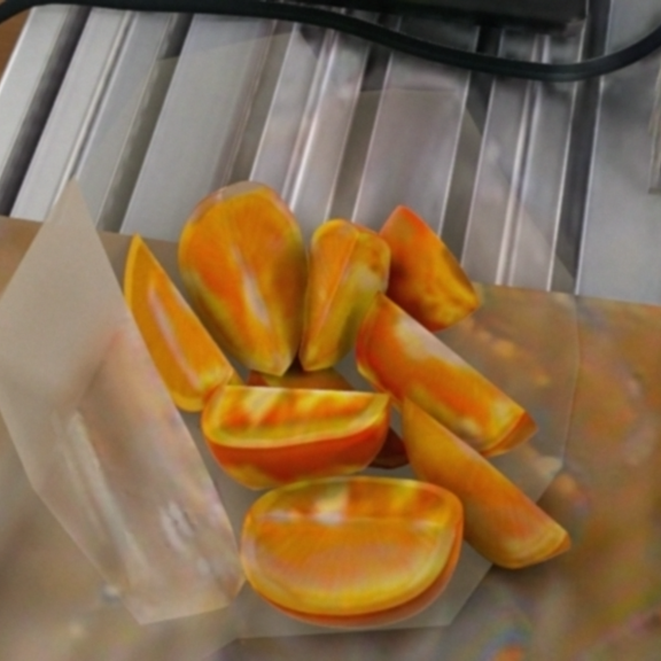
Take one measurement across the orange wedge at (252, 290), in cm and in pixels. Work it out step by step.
True size ≈ 6.6 cm
Edge pixels: (219, 189), (281, 375)
Size in pixels = √((281 − 219)² + (375 − 189)²) = 196 px
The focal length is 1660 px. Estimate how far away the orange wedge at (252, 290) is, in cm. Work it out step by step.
Distance from the camera = focal length × true size / size in pixels = 1660 × 6.6 / 196 = 55.9 cm
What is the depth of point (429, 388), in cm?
52.2
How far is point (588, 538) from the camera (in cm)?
51.5
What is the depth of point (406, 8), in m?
0.649
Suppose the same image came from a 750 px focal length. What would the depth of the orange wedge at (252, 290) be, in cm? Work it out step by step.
Distance from the camera = focal length × true size / size in pixels = 750 × 6.6 / 196 = 25.3 cm
